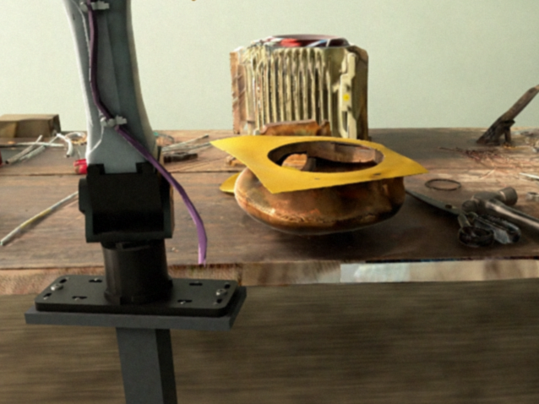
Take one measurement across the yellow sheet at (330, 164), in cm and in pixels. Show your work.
True size ≈ 22.6 cm
Edge pixels: (245, 164), (419, 164)
Size in the image = 419 - 245 = 174 px
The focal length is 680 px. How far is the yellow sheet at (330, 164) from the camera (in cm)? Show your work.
Distance from the camera = focal length · true size / size in the image = 680 · 22.6 / 174 = 88.3 cm
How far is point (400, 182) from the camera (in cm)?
91.8
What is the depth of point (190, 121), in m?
2.241
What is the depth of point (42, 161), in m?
1.289
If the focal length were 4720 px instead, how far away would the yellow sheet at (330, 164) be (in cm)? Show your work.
Distance from the camera = focal length · true size / size in the image = 4720 · 22.6 / 174 = 613.1 cm
